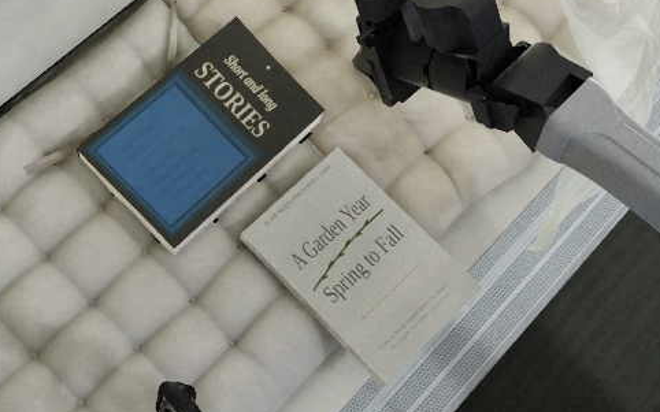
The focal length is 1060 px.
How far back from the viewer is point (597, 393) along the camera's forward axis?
77.04 inches

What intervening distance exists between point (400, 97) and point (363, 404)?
0.431 meters

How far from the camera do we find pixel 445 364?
1.351 metres

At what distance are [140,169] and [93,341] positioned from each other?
173mm

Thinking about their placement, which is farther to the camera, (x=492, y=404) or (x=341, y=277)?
(x=492, y=404)

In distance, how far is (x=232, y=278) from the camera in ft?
3.468

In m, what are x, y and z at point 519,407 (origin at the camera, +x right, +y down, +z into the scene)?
(0.339, 0.360, 1.921)

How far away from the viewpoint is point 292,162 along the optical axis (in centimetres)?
111.1

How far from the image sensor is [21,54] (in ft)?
3.355

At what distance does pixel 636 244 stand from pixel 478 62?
1.239 meters

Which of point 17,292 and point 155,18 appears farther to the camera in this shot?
point 155,18

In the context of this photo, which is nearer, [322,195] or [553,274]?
[322,195]

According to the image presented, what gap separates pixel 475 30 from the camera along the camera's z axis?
36.34 inches

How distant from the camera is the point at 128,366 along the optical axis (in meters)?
1.020

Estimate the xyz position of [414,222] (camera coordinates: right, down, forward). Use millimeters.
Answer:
(85, 17, 1083)

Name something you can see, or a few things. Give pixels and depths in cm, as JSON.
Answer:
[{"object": "black book", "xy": [186, 147], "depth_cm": 105.9}, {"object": "thick book", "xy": [343, 237], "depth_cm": 107.2}]

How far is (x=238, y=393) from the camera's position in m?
1.025

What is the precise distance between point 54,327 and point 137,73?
0.931 feet
